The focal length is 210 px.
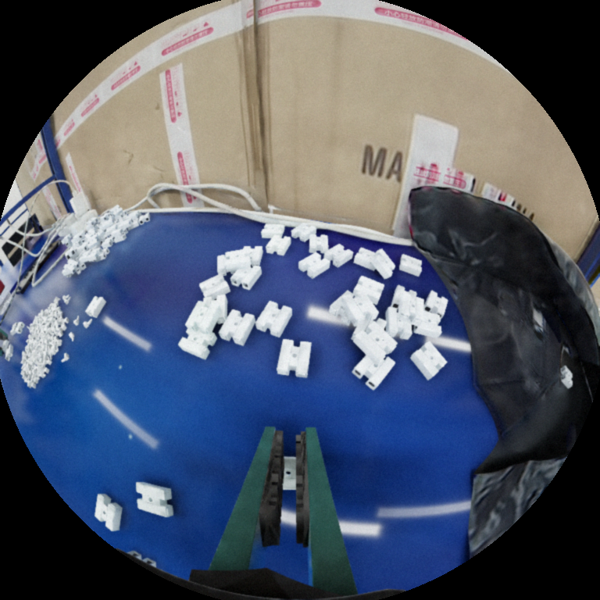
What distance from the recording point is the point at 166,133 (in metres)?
0.20

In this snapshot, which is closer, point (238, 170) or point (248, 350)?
point (248, 350)

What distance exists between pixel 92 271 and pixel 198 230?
6.57 inches

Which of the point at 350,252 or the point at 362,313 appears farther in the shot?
the point at 350,252

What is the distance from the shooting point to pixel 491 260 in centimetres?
17.1

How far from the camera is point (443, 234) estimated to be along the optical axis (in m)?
0.18

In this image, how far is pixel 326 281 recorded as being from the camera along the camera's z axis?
6.75 inches

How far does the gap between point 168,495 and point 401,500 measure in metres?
0.12

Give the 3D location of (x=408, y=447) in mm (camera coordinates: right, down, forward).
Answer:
(61, 82, 89)

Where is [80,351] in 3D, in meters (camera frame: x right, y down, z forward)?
(-0.201, 0.048, 0.117)

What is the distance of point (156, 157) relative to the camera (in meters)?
0.23

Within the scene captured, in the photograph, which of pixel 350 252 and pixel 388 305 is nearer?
pixel 388 305

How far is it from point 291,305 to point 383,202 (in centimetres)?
14.9

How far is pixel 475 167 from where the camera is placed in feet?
0.42

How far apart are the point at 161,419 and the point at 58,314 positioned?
0.21 meters

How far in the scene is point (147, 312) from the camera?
0.15 m

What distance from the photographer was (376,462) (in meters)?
0.09
